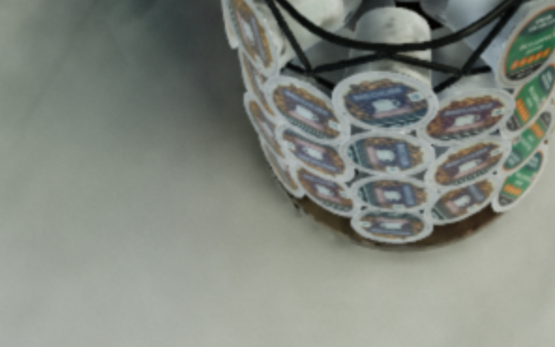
Pixel [235, 171] lies at roughly 86.6 cm from the camera.
The camera is separated from pixel [177, 235] by 85.7 cm.
Measured point to point, pixel [520, 338] and pixel [402, 241] are 9.7 cm apart.
The picture puts pixel [520, 338] at a depth of 81.0 cm.
From the viewpoint of this photo, pixel [210, 316] is 83.7 cm away.
Pixel [201, 45] and pixel [488, 284] sit about 25.6 cm from each other.
The camera sees pixel [402, 241] at a depth of 80.6 cm.
The Euclidean distance from pixel [177, 235] to pixel [210, 316] measures 6.0 cm.
